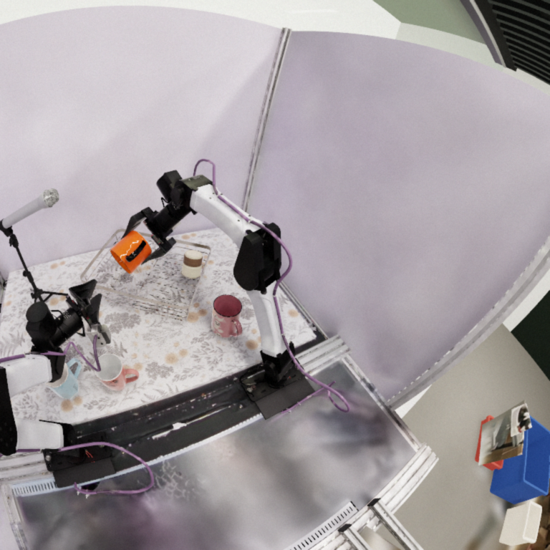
What's the depth of the point at x=322, y=233 in this frame in m?
Answer:
0.912
I want to know how far the black microphone stand located at x=37, y=293 is from the camera. (in m)
Answer:
0.667
How far off is the orange cup located at x=135, y=248 from whoever took this picture in m?
Answer:
0.617
What's the camera's distance to the pink patterned cup located at x=222, y=316 in m?
Answer:
0.763
Between the metal wire dish rack located at x=132, y=296 and the salmon pink cup located at x=112, y=374, which is further from where the shot was taken?
Answer:
metal wire dish rack
How far are the pink patterned cup located at x=222, y=316 and the orange cup located at x=135, y=248 from each other in m?
Answer:
0.311
Estimate how far the point at x=348, y=201 lies from the salmon pink cup located at x=112, y=374 in the physical scene. (in m)
Answer:
0.869
